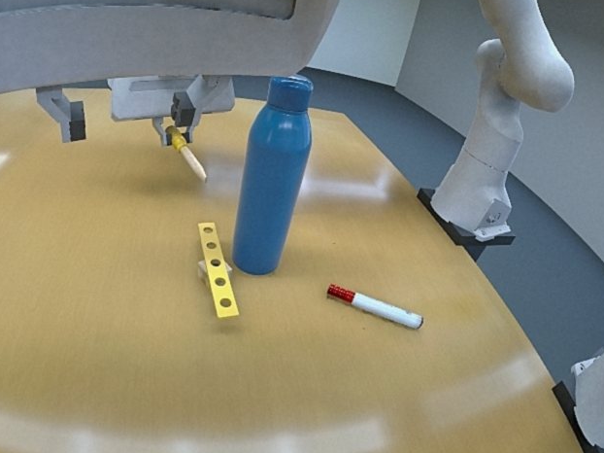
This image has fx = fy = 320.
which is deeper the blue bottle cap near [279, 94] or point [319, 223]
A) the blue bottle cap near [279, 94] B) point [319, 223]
B) point [319, 223]
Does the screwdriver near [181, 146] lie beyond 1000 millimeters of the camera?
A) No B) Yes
A) No
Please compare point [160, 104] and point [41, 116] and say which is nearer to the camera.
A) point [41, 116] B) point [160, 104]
B) point [160, 104]
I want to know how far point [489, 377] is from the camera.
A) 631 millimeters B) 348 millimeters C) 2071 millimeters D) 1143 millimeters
B) 348 millimeters
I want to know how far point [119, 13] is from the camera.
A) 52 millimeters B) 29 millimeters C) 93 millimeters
C) 93 millimeters
